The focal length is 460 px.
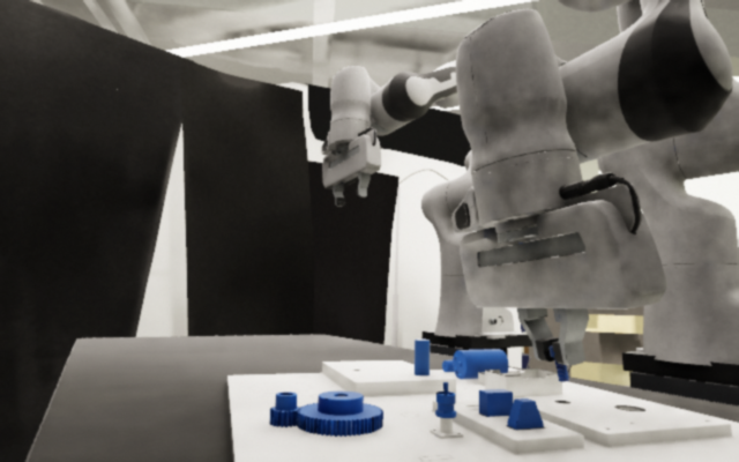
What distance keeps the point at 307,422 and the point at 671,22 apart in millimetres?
395

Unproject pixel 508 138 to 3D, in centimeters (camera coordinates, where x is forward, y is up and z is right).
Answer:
(36.8, 7.4, 11.0)

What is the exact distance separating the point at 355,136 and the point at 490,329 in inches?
20.95

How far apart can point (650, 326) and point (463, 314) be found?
1.330 feet

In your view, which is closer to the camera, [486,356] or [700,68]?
[700,68]

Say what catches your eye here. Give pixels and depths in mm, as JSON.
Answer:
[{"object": "stepped blue cylinder", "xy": [443, 402], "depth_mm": 315}, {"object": "small blue gear", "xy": [286, 407], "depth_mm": 331}, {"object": "large blue gear", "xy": [325, 418], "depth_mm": 313}, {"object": "blue block", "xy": [522, 417], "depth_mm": 302}]

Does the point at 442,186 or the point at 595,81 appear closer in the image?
the point at 595,81

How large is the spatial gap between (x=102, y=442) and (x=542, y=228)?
1.142 feet

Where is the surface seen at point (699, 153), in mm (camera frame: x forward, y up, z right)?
(681, 114, 484)

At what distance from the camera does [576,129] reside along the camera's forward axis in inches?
16.13

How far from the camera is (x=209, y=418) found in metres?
0.378

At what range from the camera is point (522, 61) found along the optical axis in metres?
0.367

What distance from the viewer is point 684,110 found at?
0.351 m

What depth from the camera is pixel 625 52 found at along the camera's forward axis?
0.365 metres

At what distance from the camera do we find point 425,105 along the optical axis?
0.972 meters

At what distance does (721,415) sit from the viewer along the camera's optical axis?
427 mm

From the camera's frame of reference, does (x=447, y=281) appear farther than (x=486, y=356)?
Yes

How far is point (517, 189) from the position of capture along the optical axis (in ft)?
1.183
